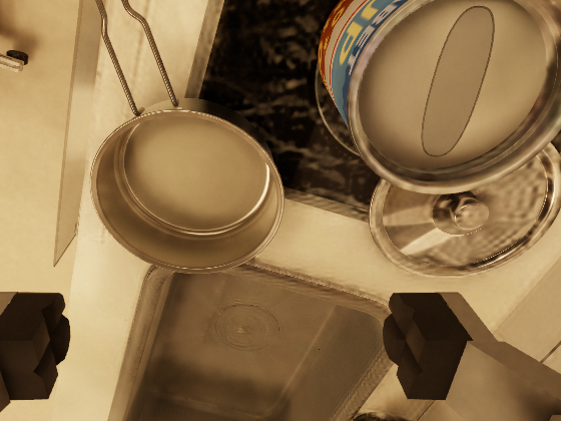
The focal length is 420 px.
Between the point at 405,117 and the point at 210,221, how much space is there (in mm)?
134

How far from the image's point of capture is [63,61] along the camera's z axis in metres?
0.824

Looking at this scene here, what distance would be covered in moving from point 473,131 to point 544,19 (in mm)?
36

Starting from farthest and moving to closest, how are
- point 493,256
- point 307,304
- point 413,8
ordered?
point 307,304, point 493,256, point 413,8

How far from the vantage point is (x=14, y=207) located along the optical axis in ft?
3.264

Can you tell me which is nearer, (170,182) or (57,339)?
(57,339)

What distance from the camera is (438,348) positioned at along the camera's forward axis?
9.2 cm

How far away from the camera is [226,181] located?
230 millimetres

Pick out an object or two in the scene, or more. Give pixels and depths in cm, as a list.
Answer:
- alphabet soup can (485, 56): 13.8 cm
- round metal container (162, 201): 23.6 cm

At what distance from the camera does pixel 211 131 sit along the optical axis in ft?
0.697

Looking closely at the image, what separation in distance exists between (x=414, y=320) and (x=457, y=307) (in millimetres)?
12

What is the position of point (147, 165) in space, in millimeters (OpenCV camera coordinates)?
(-74, -25, 223)

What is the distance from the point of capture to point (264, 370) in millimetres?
414

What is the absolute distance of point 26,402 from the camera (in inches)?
54.69

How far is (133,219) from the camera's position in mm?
231

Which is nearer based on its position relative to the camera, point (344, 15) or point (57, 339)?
point (57, 339)

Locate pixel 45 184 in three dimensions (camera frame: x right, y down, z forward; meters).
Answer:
(-0.585, -0.063, 0.967)

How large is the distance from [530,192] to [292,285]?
0.137 metres
